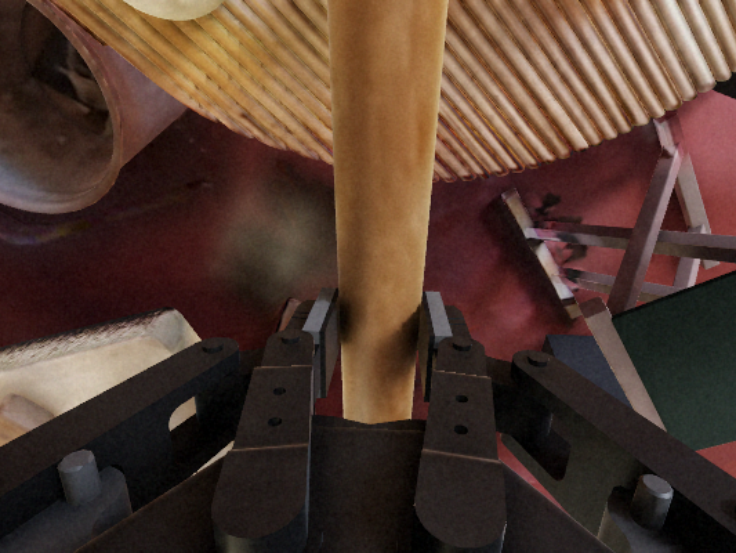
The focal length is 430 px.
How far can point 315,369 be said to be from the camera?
0.116 meters

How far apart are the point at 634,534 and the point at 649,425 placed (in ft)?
0.074

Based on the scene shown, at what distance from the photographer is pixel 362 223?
118mm

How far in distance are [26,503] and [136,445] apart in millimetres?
18

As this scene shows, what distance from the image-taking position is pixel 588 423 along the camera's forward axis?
3.28 inches

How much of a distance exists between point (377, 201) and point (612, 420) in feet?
0.241

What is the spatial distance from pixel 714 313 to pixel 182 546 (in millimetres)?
454

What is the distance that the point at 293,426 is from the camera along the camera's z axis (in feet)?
0.242

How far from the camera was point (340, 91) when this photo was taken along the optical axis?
0.339ft

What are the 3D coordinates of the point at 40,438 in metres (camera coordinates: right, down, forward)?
(-0.057, 0.028, 0.078)

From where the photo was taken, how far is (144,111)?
43.7 cm

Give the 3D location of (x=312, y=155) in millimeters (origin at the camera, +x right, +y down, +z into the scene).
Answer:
(-33, -73, 259)

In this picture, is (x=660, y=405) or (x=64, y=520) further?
(x=660, y=405)

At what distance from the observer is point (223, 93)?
241 mm

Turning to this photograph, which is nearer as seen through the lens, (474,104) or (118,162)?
(474,104)

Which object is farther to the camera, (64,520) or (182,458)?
(182,458)

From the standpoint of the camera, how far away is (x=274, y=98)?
24.2 cm
